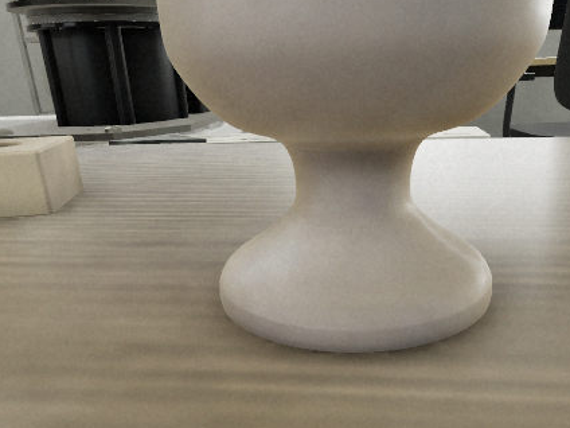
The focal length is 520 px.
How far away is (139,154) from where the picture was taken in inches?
9.04

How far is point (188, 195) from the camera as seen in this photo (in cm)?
14.9

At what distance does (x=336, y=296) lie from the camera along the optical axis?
0.204ft

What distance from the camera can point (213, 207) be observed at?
0.440ft

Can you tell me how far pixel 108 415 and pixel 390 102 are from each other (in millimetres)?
43

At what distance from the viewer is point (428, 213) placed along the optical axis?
0.119m

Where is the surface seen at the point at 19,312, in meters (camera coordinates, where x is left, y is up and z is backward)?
(0.039, -0.016, -0.079)

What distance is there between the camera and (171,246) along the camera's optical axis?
10.6 cm

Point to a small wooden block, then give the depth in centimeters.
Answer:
(38, 185), 13.4 centimeters

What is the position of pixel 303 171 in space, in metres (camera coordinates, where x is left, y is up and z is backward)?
(-0.003, 0.005, -0.071)

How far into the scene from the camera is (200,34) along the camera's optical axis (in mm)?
56

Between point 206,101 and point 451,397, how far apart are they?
0.044 m

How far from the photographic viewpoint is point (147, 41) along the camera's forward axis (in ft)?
1.110

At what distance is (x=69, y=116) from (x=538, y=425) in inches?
13.62

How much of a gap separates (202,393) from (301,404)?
0.037 ft
